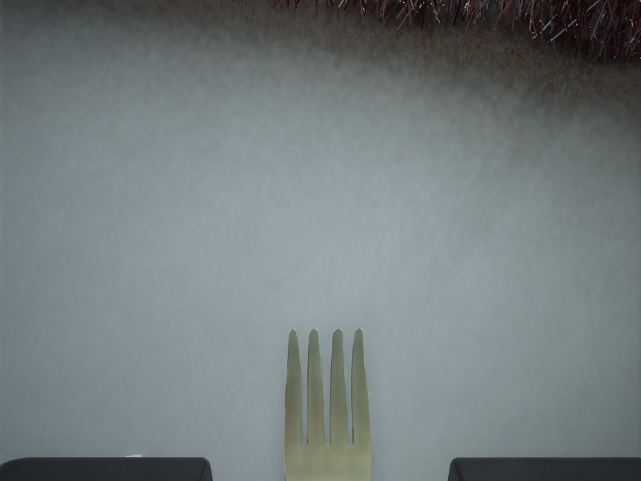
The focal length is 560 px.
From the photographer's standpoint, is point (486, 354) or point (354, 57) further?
point (354, 57)

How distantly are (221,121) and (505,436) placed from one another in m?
0.17

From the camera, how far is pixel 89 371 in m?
0.21

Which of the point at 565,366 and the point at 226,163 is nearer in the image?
the point at 565,366

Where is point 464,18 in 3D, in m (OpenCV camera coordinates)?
(0.065, -0.100, 0.253)

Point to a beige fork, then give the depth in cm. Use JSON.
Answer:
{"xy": [342, 467], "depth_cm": 15.4}

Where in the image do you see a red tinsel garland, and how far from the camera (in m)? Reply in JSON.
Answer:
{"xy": [588, 6], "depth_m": 0.236}

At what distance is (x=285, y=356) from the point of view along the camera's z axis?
0.696 ft

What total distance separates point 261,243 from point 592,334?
13.1 centimetres

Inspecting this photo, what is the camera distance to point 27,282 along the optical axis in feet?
0.74

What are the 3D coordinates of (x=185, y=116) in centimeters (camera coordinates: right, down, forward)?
(-5.9, -5.4, 24.6)

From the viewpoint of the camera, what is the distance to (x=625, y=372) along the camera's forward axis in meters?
0.20

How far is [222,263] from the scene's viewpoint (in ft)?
0.74

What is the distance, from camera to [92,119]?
24.8cm

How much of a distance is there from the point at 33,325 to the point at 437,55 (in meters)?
0.20

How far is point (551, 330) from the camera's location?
0.693ft

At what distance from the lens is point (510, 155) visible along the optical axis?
9.22 inches

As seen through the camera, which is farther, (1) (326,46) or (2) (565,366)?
(1) (326,46)

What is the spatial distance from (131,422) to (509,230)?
162 millimetres
